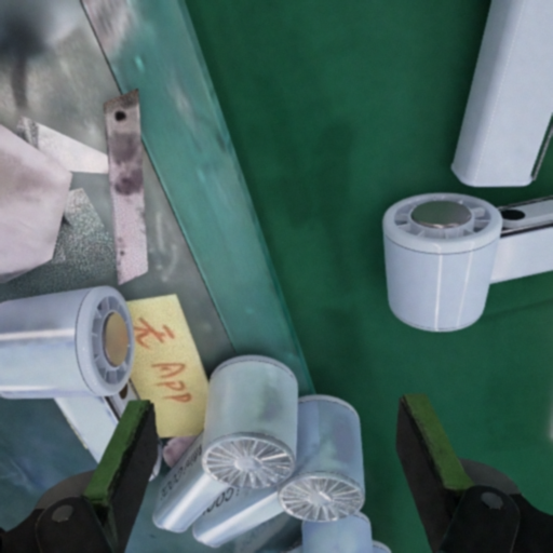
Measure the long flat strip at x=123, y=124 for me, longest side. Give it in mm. Approximately 99 millimetres.
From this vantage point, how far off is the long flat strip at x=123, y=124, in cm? Looks like 21.0 centimetres.
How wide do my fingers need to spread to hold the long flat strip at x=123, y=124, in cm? My estimate is 1.7 centimetres.
